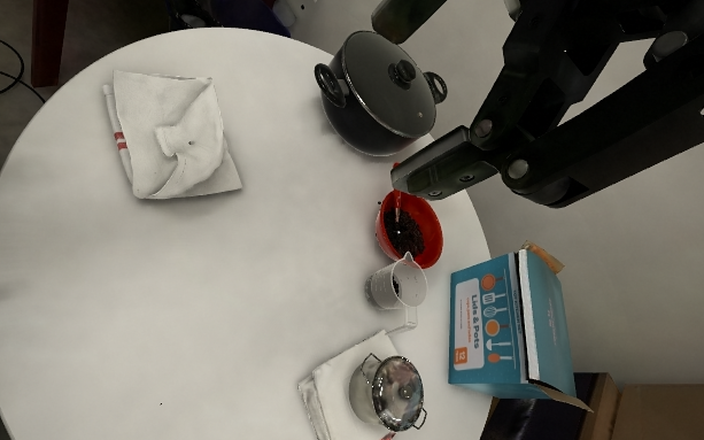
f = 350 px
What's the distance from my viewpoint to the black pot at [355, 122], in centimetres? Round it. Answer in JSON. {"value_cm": 65}
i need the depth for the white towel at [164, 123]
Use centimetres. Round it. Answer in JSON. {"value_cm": 50}
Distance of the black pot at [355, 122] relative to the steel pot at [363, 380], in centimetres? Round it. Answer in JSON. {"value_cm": 44}
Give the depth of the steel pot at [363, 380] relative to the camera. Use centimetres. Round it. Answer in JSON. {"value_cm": 50}
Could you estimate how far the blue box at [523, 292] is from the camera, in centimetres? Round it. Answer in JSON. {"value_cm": 60}
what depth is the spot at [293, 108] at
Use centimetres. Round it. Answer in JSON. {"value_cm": 67}
